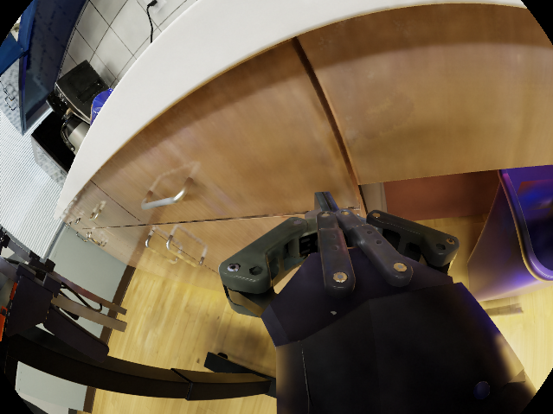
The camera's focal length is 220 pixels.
In camera coordinates, the wooden drawer at pixel (89, 200) has a depth of 43 centimetres.
Along the camera's viewing axis, the spot at pixel (174, 84) is 10 centimetres out.
Going straight from the spot at pixel (211, 394) to the wooden drawer at pixel (89, 200) covers 58 centimetres.
Between the spot at pixel (80, 105) and the spot at pixel (398, 277), the lens is nearest to the spot at pixel (398, 277).
The camera sees the spot at pixel (196, 85) at a depth of 10 centimetres.
Along the camera's viewing axis, the spot at pixel (211, 394) is 38 centimetres out.
